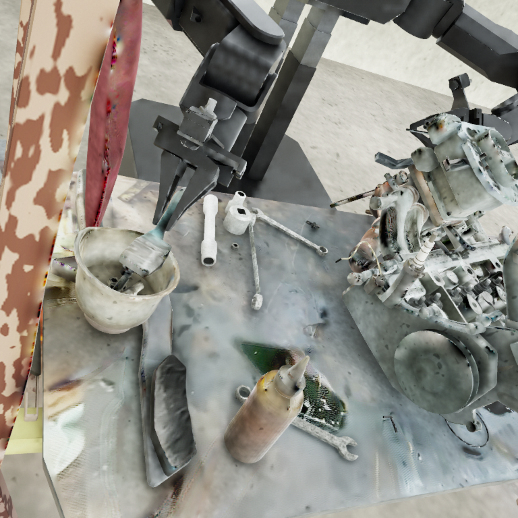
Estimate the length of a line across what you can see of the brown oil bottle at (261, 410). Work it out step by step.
Physical span ≈ 4.6 cm
Edge pixels: (246, 399), (286, 428)
Apparent span = sqrt((286 - 246)^2 + (428 - 399)^2) = 49 px
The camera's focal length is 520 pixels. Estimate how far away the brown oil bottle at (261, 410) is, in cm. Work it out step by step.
Depth = focal length * physical span / apparent span = 520 * 4.6 / 49 = 48.8 cm
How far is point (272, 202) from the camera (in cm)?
91.9
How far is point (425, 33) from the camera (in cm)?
115.4
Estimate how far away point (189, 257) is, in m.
0.732
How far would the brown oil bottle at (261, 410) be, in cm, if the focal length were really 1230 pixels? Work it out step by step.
Depth = focal length * physical span / apparent span = 1230 * 4.6 / 49 = 115.5 cm
